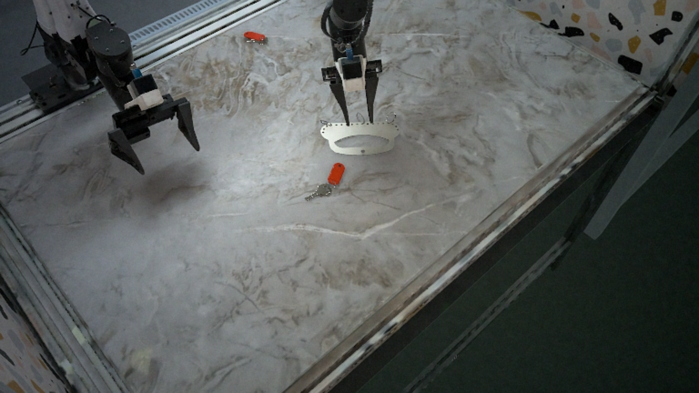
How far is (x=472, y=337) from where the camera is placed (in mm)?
1489

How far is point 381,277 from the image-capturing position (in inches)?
35.62

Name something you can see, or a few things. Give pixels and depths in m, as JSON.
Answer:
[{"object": "grey key holder", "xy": [343, 131], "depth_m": 1.086}]

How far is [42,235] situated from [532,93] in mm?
944

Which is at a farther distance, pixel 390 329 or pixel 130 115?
pixel 130 115

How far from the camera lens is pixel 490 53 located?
1.237 metres

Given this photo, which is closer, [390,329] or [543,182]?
[390,329]

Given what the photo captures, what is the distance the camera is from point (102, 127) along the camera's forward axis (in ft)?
3.542

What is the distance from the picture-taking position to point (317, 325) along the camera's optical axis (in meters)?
0.855

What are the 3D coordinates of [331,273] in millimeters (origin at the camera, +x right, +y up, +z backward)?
(-28, -122, -907)

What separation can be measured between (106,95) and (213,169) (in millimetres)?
297

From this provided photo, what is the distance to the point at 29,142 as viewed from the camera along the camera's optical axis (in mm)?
1054

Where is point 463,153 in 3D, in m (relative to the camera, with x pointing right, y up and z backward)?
(0.212, 0.080, -1.064)

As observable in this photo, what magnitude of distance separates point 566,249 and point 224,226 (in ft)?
3.751

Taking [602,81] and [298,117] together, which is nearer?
[298,117]

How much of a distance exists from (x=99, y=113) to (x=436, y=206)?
664 millimetres

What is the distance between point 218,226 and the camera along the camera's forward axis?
95.4cm

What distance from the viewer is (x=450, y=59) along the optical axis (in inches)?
48.08
